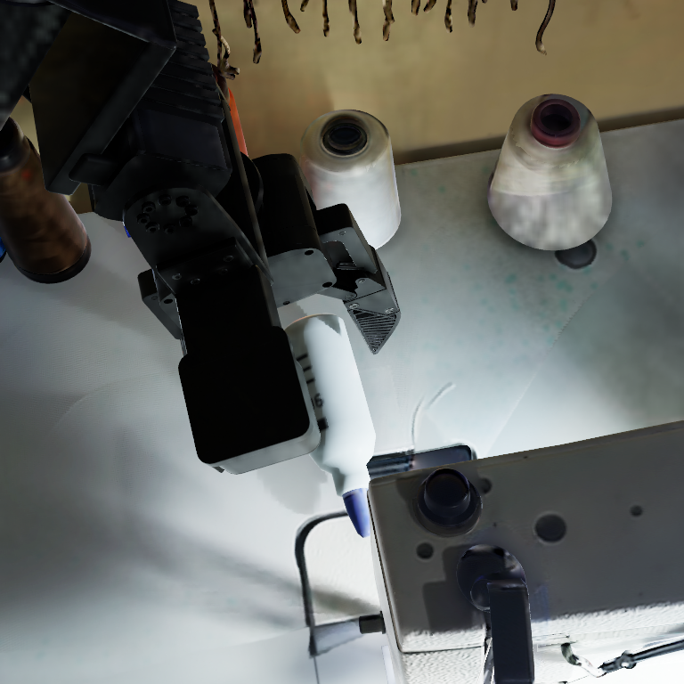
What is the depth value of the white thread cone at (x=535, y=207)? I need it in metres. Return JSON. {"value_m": 0.704}
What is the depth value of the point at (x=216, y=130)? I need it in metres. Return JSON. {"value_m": 0.440}
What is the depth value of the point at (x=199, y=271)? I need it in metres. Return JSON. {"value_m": 0.463}
